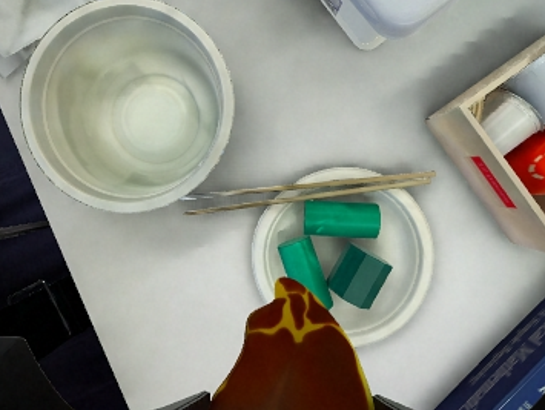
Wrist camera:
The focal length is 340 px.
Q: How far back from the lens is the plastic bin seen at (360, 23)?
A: 22.9 centimetres
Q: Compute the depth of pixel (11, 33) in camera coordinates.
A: 26.8 centimetres
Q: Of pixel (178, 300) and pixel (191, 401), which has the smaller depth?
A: pixel (191, 401)
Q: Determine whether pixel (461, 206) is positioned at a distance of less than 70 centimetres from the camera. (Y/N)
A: Y
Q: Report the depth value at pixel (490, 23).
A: 27.6 centimetres
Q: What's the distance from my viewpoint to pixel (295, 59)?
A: 28.8 centimetres
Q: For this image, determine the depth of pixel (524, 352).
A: 27.3 centimetres
